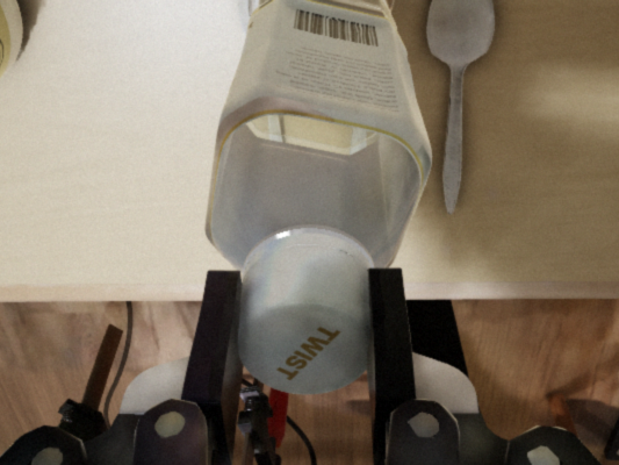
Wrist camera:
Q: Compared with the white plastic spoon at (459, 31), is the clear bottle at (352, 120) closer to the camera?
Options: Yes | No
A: Yes
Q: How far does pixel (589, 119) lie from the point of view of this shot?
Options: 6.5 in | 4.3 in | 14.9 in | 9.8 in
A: 14.9 in
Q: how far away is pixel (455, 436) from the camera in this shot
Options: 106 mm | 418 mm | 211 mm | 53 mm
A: 106 mm
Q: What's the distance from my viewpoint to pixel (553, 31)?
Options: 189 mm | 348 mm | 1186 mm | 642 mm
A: 348 mm
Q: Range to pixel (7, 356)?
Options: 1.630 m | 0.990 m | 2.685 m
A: 1.630 m
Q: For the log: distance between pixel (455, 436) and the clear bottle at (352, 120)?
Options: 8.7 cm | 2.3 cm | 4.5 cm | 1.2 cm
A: 8.7 cm
